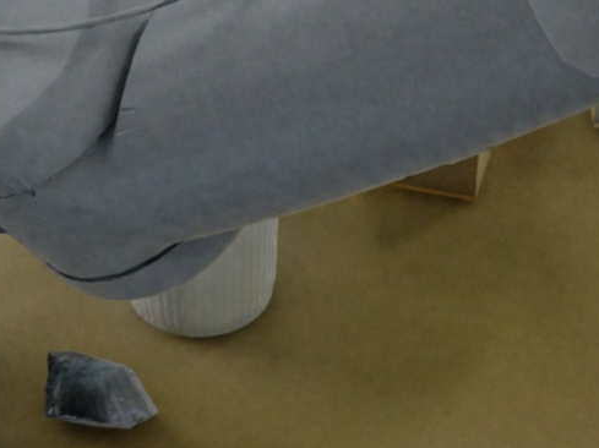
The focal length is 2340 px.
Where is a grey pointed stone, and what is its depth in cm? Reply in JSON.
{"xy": [124, 406], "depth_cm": 121.9}
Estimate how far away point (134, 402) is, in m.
1.22
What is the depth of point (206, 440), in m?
1.23
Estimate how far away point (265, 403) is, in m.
1.25
